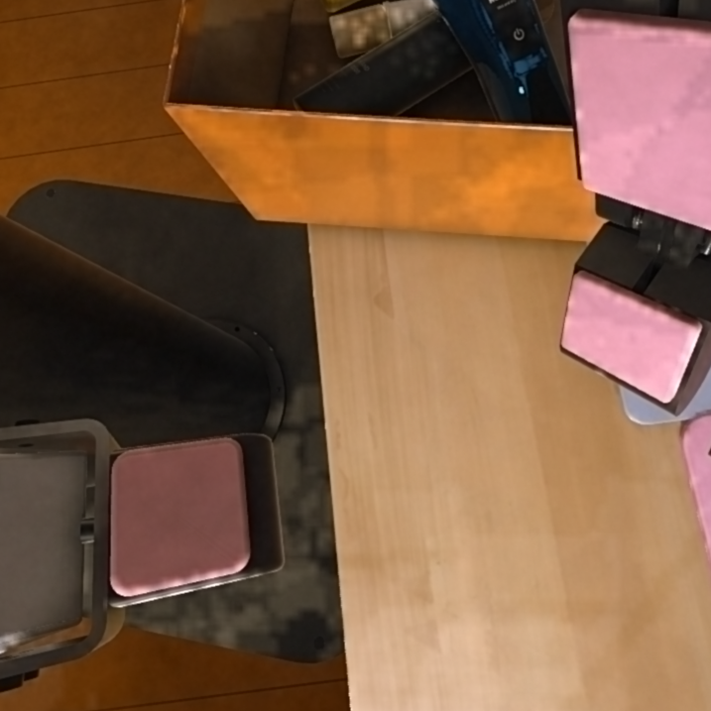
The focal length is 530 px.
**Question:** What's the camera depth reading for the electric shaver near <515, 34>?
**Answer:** 256 mm

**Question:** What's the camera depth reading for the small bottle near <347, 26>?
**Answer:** 318 mm

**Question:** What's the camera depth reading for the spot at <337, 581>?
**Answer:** 637 mm

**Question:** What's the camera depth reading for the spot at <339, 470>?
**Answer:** 307 mm

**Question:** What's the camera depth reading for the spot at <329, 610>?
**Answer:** 634 mm

